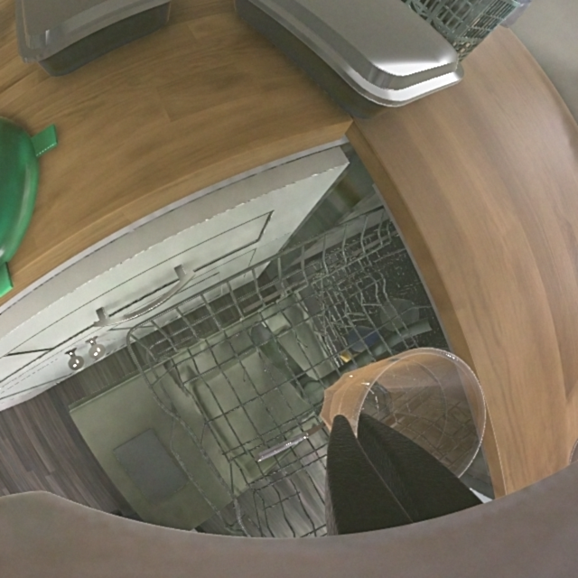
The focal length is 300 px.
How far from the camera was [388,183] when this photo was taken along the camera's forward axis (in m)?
0.224

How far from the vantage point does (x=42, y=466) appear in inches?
31.99

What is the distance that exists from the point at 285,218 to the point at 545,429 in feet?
1.388

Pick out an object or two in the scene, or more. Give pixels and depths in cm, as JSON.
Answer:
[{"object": "drawer", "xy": [80, 286], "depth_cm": 19.2}, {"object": "dishwasher rack", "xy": [272, 346], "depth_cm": 49.3}]

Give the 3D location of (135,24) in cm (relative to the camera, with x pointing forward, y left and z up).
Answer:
(16.3, 13.4, 23.0)

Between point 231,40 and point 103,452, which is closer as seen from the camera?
point 231,40

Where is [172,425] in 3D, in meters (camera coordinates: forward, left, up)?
(0.330, 0.146, -0.172)

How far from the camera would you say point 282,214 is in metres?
0.322

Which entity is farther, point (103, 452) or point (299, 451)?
point (299, 451)

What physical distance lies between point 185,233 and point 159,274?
109mm

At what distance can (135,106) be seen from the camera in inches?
7.12

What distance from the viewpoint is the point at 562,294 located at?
0.264 meters

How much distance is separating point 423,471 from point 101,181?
23.8 centimetres

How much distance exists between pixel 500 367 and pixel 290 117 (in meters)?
0.288

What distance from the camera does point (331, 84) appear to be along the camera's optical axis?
19.6 cm

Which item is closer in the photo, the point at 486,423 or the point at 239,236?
the point at 486,423

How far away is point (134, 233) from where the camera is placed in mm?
205

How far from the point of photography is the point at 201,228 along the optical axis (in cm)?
23.0
